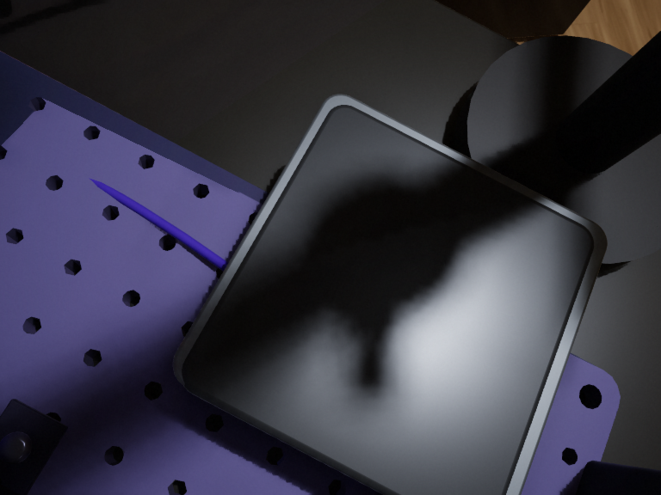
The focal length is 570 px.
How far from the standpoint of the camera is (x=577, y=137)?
23.6 centimetres

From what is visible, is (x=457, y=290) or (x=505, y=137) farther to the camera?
(x=505, y=137)

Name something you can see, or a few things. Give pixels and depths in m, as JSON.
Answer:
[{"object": "small computer", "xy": [405, 355], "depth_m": 0.185}]

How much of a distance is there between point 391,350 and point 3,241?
152 millimetres

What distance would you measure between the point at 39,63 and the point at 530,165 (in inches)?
8.69

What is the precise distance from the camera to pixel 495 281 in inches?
7.72

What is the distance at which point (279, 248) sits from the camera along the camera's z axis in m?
0.189

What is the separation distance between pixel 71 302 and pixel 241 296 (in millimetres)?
75

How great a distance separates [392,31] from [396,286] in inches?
5.89

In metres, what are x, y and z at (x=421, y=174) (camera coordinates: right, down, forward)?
(0.032, -0.026, 0.204)

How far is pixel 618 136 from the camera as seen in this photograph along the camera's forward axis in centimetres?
21.9

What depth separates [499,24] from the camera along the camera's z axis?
1123mm

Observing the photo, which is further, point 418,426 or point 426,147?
point 426,147

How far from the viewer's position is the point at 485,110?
0.251m

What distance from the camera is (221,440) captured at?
0.208m

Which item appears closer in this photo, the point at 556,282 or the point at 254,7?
the point at 556,282

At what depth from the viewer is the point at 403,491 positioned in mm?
173

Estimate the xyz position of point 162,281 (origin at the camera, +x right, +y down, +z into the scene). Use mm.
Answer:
(-65, 13, 220)
